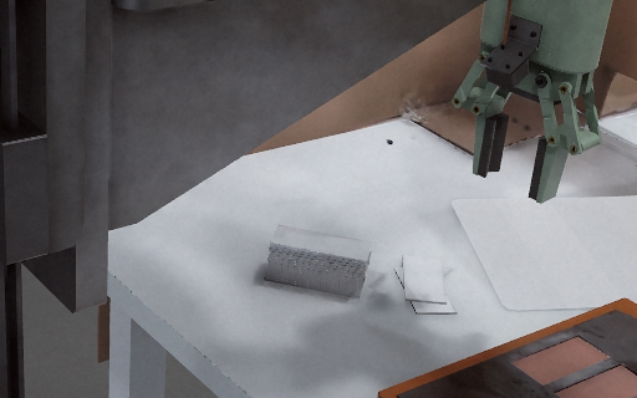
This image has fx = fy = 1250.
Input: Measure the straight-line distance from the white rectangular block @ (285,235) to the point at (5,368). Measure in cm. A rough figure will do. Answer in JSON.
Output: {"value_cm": 65}
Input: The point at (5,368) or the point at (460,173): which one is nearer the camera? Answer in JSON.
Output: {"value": "point at (5,368)"}
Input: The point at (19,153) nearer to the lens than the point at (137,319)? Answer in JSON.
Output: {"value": true}
